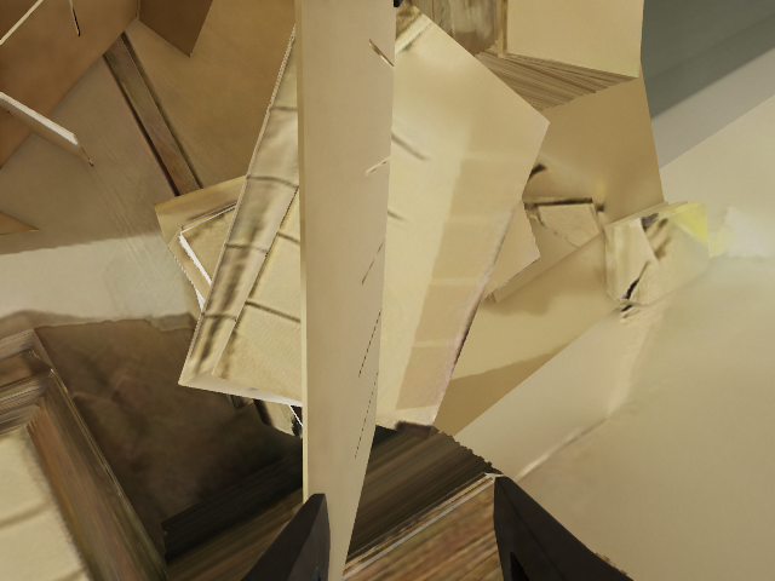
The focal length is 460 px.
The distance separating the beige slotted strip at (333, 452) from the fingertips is 0.087 m.
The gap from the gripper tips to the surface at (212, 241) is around 0.300 m.
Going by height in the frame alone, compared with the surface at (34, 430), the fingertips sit lower.
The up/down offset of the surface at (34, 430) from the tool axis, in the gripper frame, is 0.106 m down.
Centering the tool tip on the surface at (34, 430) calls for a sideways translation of 0.238 m left.
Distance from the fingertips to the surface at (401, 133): 0.321 m.
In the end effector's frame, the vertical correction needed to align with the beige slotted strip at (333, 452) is 0.042 m down.
